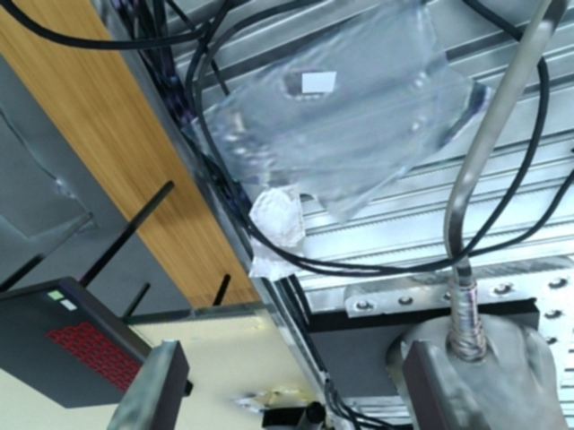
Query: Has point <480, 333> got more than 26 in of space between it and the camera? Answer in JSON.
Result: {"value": false}
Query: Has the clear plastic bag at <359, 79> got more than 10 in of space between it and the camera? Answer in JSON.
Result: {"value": false}
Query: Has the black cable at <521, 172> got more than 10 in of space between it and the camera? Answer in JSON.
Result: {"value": false}
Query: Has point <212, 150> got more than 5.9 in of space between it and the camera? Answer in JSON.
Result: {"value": true}
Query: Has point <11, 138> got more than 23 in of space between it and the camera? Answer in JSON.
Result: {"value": true}
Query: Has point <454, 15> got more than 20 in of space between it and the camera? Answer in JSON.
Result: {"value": false}
